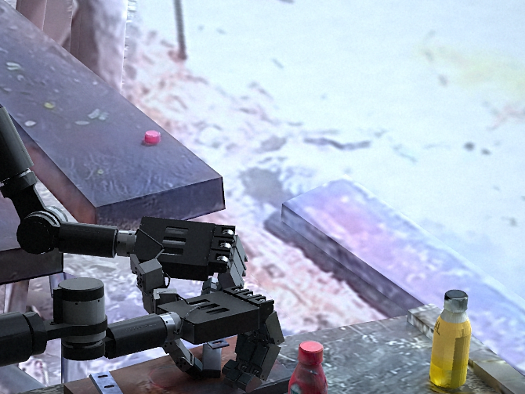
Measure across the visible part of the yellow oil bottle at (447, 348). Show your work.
Physical span ≈ 5.8 cm
Edge pixels: (431, 347), (469, 351)
Span in pixels = √((469 - 431)² + (351 - 347)²) = 38 px
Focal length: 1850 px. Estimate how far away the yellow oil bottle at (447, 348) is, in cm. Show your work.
Distance from the camera = focal length · physical span / span in pixels = 1850 · 5.8 / 38 = 282.4 cm
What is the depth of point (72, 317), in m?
2.607
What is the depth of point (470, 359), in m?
2.964
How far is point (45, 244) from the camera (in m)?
2.938
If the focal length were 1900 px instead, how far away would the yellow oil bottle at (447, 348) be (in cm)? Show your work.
Distance from the camera = focal length · physical span / span in pixels = 1900 · 5.8 / 38 = 290.0 cm
